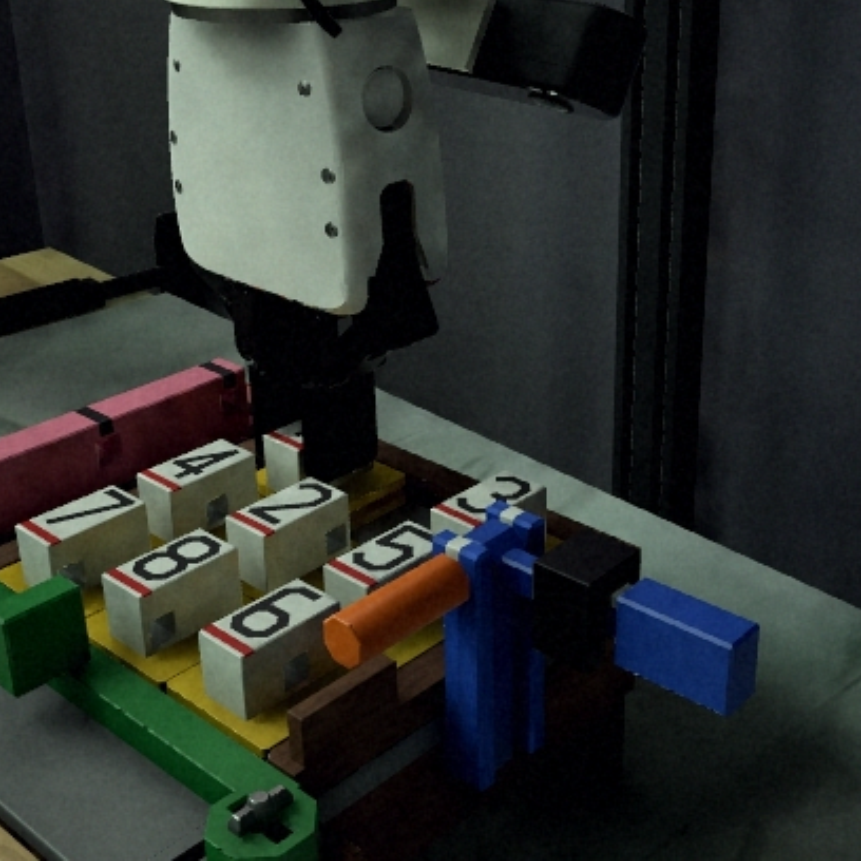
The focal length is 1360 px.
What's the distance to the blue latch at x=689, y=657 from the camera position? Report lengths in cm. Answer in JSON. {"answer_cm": 34.7}
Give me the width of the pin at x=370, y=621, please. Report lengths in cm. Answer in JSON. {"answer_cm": 1.5}
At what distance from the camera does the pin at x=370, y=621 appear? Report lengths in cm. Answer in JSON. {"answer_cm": 35.7}
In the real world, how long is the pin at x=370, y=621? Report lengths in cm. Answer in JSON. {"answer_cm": 4.4}
